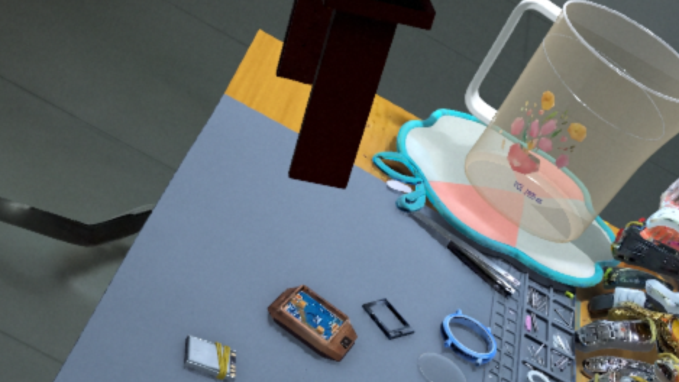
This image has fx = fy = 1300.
Input: What's the depth of the clear plastic pitcher located at <584, 68> in this frame?
Output: 97.0 cm
Input: Report the depth value at the silver battery located at <204, 352>.
Output: 74.4 cm
Input: In the actual world, the silver battery located at <204, 352> is how far from the copper watch case located at <333, 342>?
Output: 9.5 cm
Input: From the camera, how far is point <459, 300>?
Output: 93.2 cm
